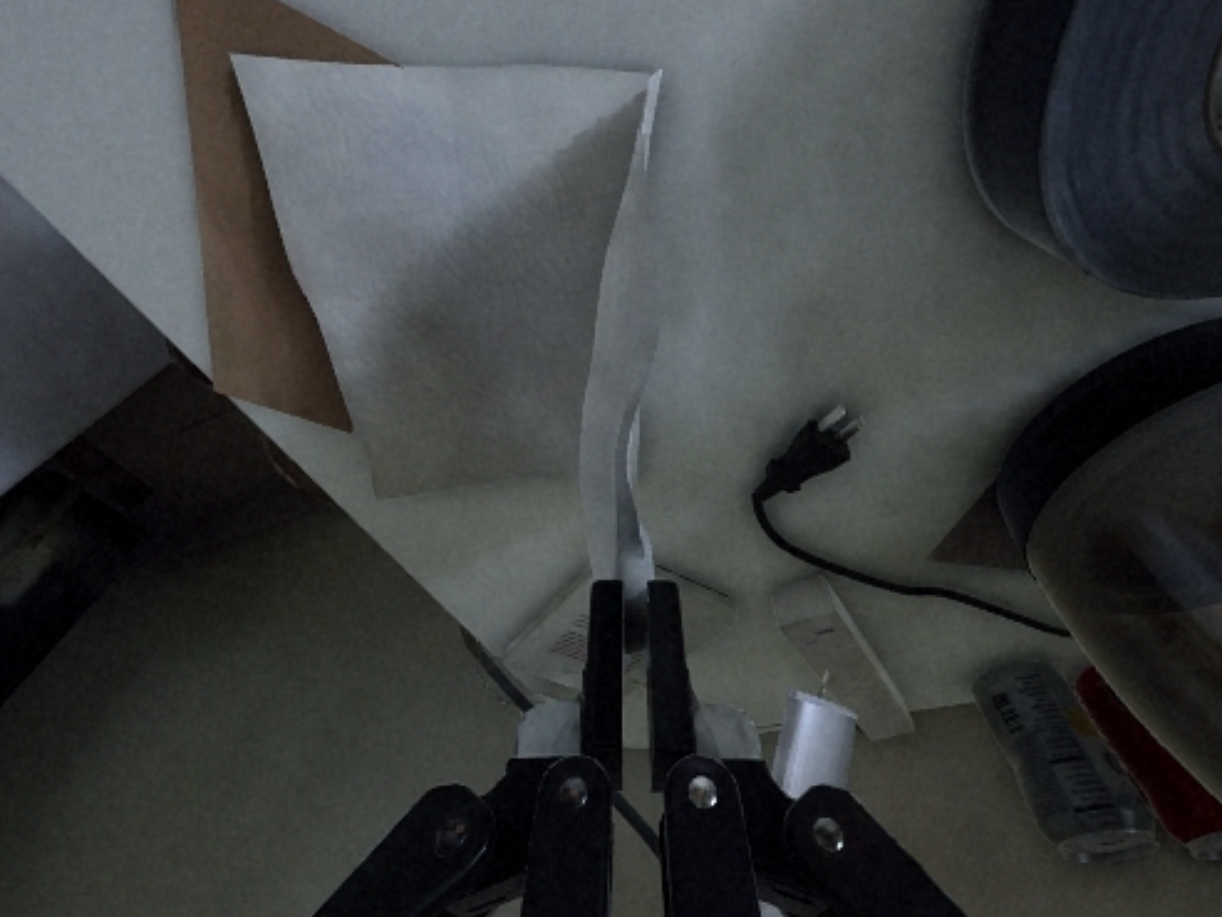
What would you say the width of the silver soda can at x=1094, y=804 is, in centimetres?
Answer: Around 6.6 centimetres.
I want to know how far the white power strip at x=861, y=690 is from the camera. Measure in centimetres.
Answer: Around 39.2 centimetres.
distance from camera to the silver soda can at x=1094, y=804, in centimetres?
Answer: Around 34.1 centimetres.
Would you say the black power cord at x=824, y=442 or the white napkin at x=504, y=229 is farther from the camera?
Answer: The black power cord.
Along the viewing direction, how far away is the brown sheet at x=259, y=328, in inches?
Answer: Around 9.2 inches.
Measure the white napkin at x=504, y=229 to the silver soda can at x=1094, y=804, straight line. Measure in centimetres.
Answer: Around 48.2 centimetres.
